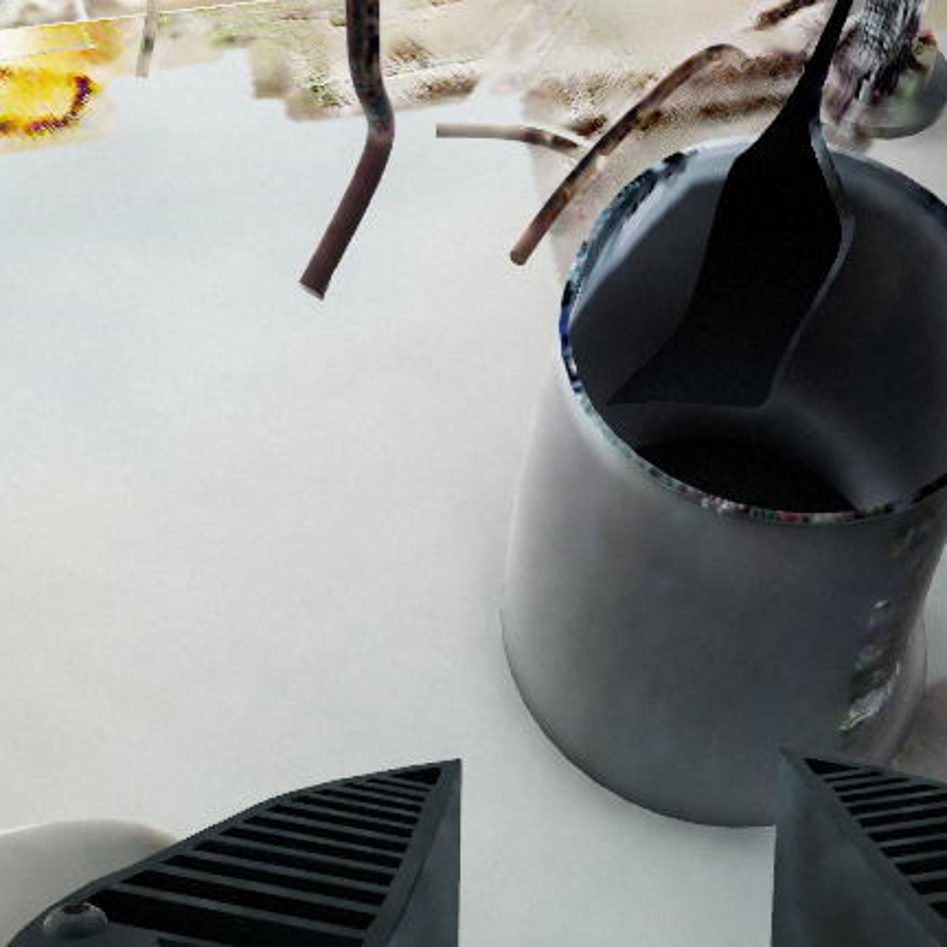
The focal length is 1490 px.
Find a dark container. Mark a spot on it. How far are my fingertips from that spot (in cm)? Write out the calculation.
Where the fingertips would meet: at (616, 897), depth ≈ 13.6 cm
Dark container: at (735, 494), depth ≈ 31.7 cm
Forward = object depth - fingertip depth = 31.7 - 13.6 = 18.1 cm
Right of the fingertips ≈ 3.5 cm
Down from the fingertips ≈ -3.4 cm
Distance = sqrt(forward^2 + right^2 + down^2) = sqrt(18.1^2 + 3.5^2 + (-3.4)^2) = 18.7 cm
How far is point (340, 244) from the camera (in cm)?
33.8
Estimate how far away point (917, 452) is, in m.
0.249
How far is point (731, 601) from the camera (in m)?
0.221
